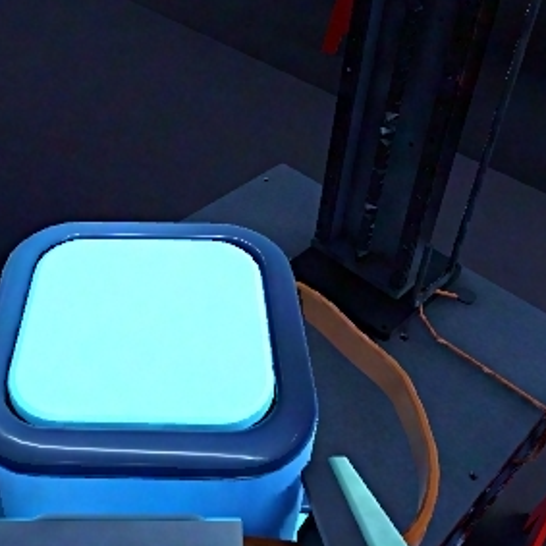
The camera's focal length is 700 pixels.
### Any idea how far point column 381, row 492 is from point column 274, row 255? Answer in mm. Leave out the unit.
647

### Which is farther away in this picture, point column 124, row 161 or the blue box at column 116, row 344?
point column 124, row 161

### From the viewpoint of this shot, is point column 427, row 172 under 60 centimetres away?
No

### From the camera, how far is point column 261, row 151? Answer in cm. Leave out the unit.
189.0

